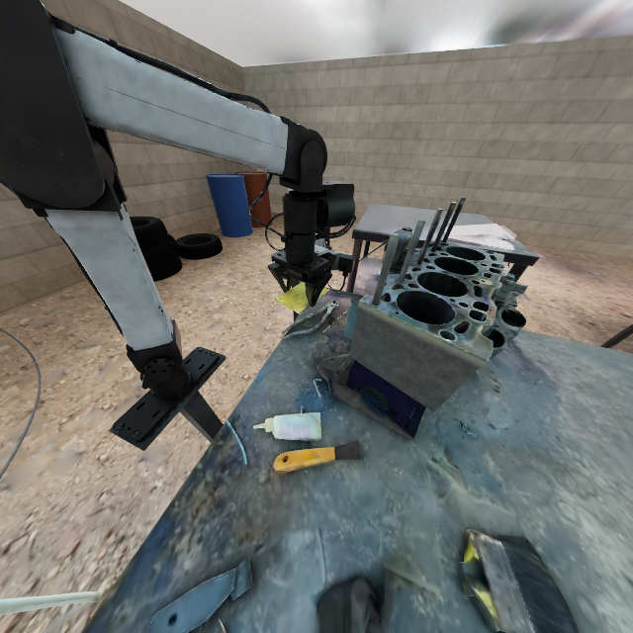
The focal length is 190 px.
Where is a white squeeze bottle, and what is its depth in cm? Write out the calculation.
Position in the image: (300, 427)
Edge pixels: (272, 426), (320, 426)
Size in the image = 320 − 272 = 48 px
Real size ≈ 9.0 cm
Distance = focal length × real size / size in the image = 190 × 9.0 / 48 = 35.6 cm
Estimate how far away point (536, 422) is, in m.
0.384
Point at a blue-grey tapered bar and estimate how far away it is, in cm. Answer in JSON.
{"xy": [186, 611], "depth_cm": 20.8}
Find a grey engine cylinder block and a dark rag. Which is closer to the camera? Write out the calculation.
Grey engine cylinder block: at (438, 309), depth ≈ 28.9 cm
Dark rag: at (346, 612), depth ≈ 21.1 cm
Depths: 21.1 < 28.9
Closer: dark rag
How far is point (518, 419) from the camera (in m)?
0.387
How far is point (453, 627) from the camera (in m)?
0.214
